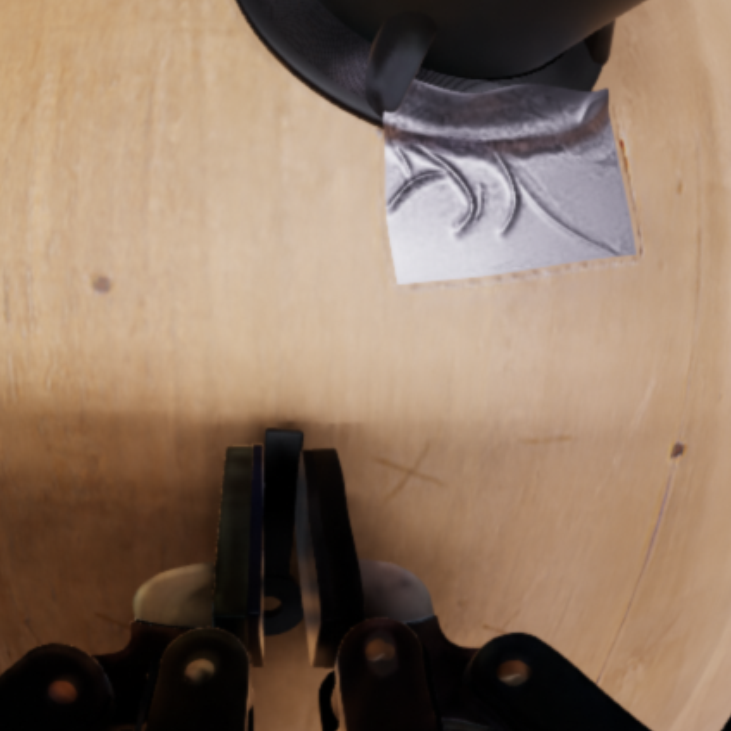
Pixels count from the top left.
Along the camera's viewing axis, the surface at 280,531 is 4.2 inches out.
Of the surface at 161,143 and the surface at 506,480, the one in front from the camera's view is the surface at 161,143.
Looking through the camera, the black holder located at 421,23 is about 3.0 inches away.
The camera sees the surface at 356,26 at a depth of 3.5 inches.
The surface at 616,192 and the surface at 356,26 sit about 3.1 inches from each other.
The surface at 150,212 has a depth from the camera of 3.9 inches.
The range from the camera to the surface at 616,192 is 4.8 inches.
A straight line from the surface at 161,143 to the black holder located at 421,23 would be 2.4 inches long.
